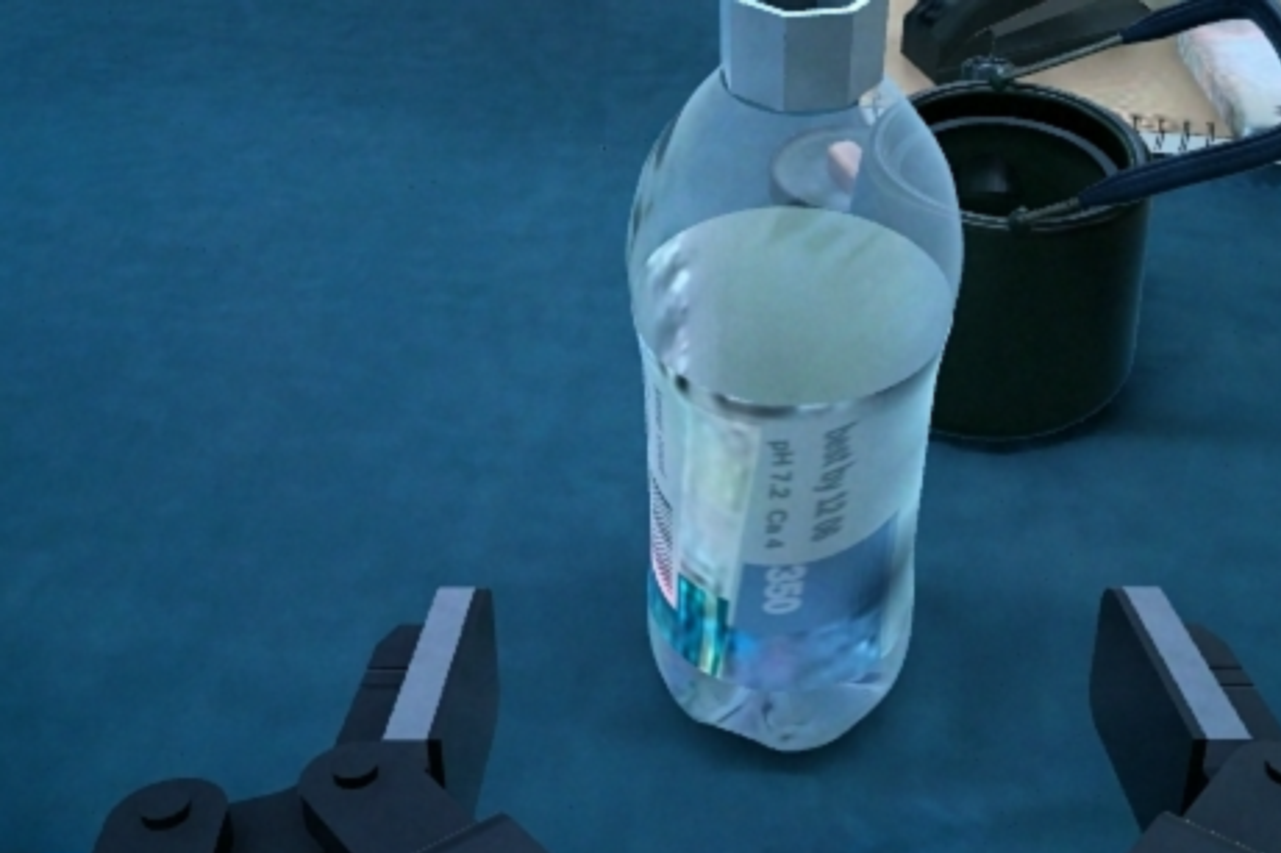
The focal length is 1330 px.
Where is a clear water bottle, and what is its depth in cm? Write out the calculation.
Location: (823, 393)
Endpoints: (644, 375), (936, 375)
Apparent size = 936 − 644 = 292 px
Real size ≈ 5.1 cm
Depth = focal length × real size ÷ apparent size = 1330 × 5.1 ÷ 292 = 23.2 cm
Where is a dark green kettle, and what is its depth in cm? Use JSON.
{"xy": [1012, 179], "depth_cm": 39.3}
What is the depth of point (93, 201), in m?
0.460
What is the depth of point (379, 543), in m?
0.345
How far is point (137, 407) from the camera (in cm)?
38.4
